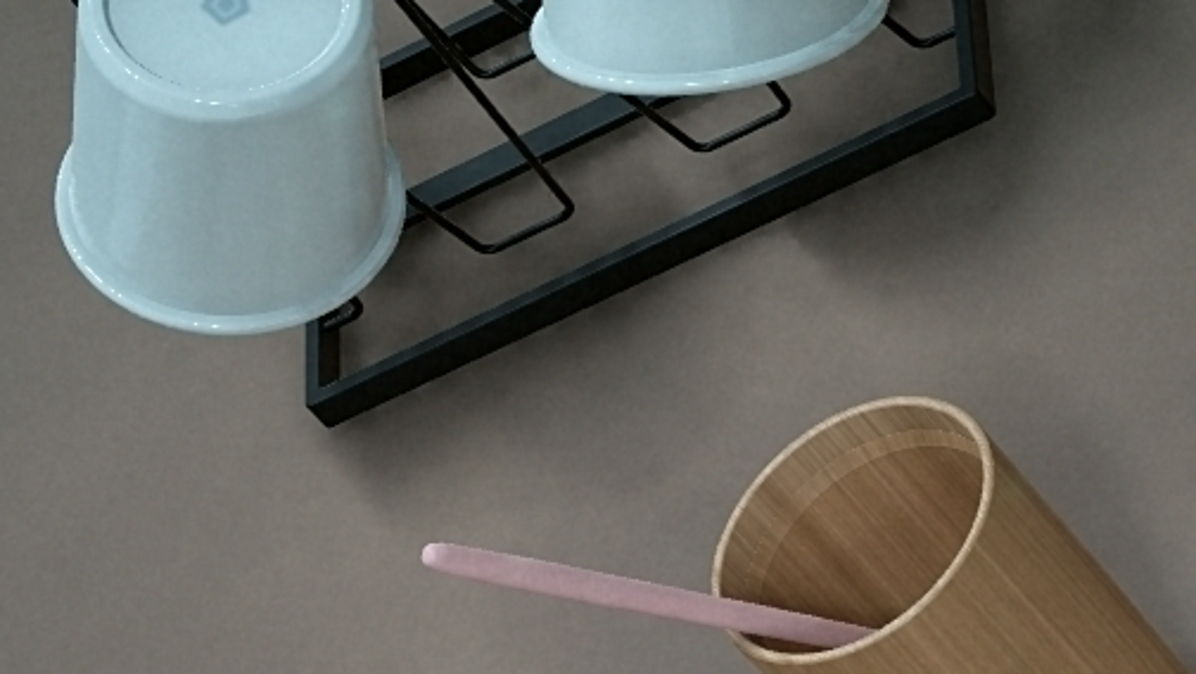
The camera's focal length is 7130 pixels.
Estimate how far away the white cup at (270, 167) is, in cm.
206.7
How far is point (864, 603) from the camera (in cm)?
179.6
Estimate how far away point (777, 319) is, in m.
2.004
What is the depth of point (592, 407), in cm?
202.6
